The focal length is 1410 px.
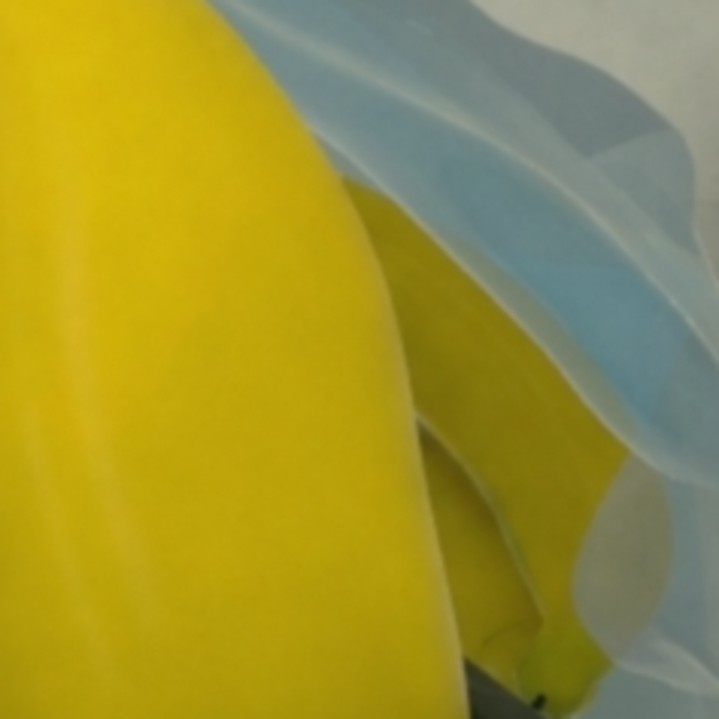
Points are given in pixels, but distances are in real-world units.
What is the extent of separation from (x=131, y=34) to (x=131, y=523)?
46mm

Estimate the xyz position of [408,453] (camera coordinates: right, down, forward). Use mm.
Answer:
(4, 8, 118)

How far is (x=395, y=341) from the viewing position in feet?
0.416

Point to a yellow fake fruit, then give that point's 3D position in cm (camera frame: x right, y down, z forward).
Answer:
[47, 620], at (-2.2, 1.8, 9.5)

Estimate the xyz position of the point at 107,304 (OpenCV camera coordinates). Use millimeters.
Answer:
(-19, -4, 105)

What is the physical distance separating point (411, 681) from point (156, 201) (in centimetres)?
4.2

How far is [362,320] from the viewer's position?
11.9 cm

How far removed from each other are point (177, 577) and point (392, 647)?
0.018m

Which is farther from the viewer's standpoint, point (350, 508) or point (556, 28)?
point (556, 28)

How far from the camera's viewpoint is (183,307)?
10.7 centimetres

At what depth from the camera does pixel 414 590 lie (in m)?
0.108

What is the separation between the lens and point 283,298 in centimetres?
11.2

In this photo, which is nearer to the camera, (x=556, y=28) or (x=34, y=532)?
(x=34, y=532)

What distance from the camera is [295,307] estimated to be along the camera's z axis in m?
0.113

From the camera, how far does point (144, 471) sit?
99mm

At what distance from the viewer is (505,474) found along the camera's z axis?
11.75 inches
